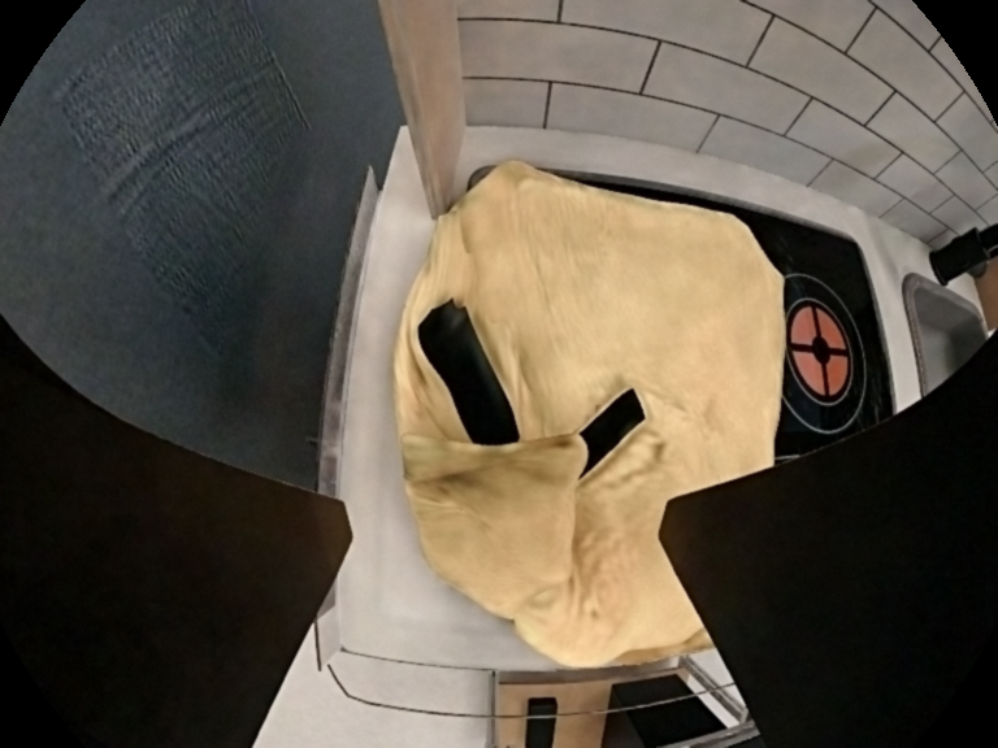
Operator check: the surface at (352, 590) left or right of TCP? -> left
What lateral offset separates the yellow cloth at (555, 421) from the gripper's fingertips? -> right 19mm
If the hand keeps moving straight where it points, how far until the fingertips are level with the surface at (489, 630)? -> about 29mm
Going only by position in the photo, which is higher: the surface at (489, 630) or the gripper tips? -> the gripper tips
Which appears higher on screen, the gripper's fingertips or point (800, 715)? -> the gripper's fingertips
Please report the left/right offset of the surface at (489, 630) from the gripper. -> left 6mm
